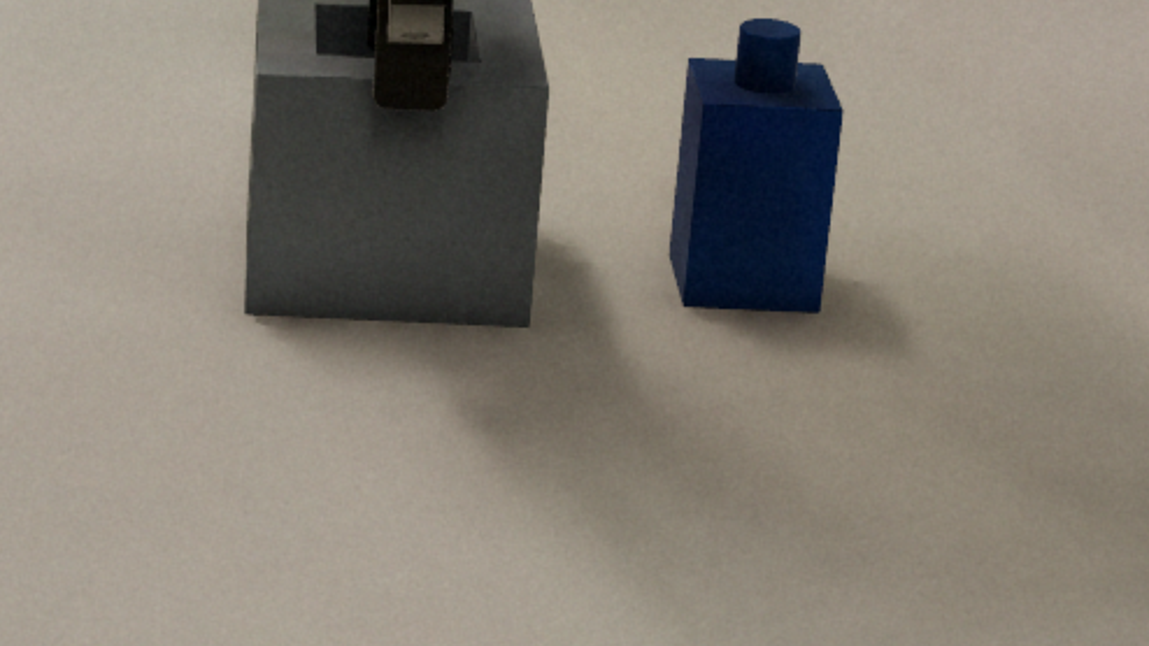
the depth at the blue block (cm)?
roughly 113.1 centimetres
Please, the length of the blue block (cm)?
roughly 9.3 centimetres
